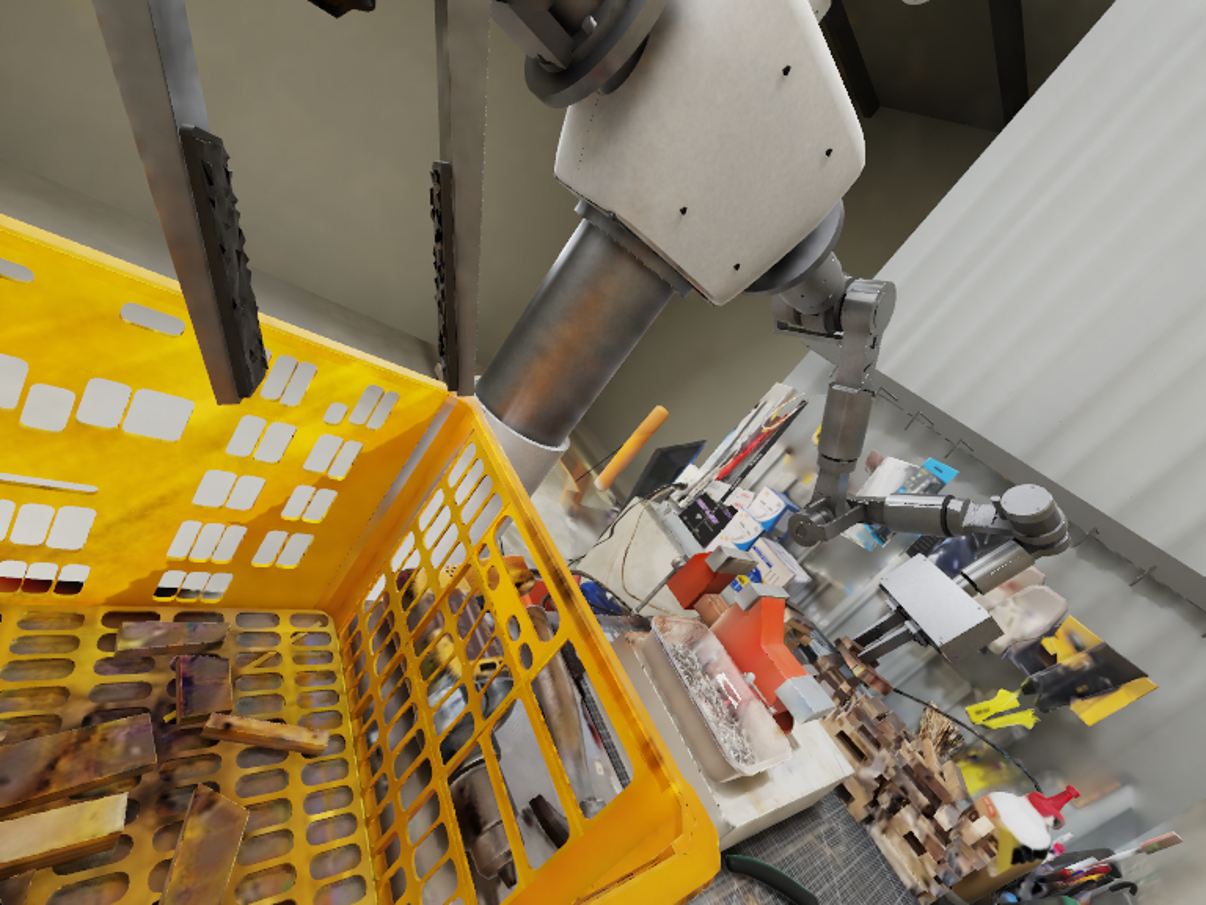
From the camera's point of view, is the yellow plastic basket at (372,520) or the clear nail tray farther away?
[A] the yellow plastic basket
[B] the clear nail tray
B
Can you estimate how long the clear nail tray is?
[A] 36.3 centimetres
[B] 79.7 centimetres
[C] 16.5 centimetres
C
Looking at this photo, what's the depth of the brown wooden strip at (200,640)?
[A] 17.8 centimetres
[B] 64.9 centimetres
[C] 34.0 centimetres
C
